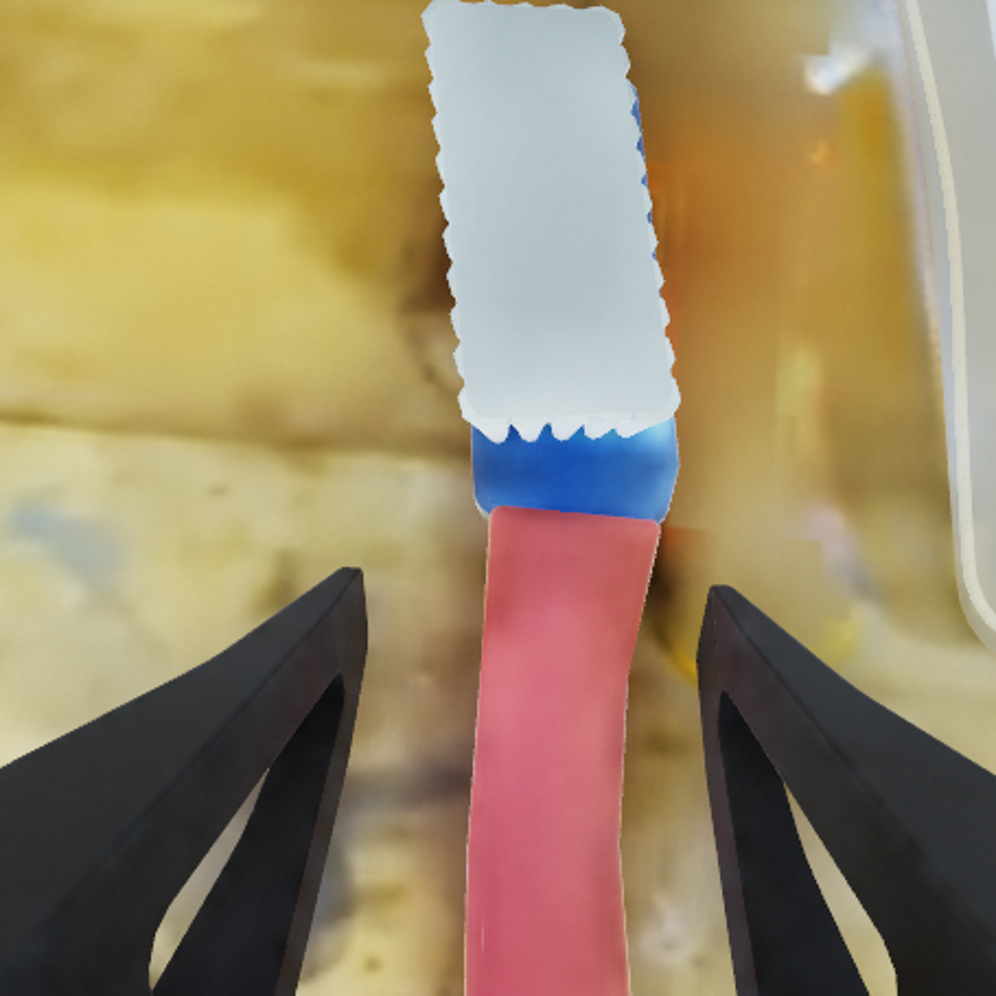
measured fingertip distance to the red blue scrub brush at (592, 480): 0.02 meters.
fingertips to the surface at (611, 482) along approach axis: 0.01 meters.
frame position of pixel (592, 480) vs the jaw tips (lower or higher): Higher.
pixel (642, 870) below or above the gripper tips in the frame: Below.
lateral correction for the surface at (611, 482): 0.01 meters right.
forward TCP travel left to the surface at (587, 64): 0.03 meters.
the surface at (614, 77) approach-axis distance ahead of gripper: 0.03 meters.
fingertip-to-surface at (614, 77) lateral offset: 0.01 meters right.
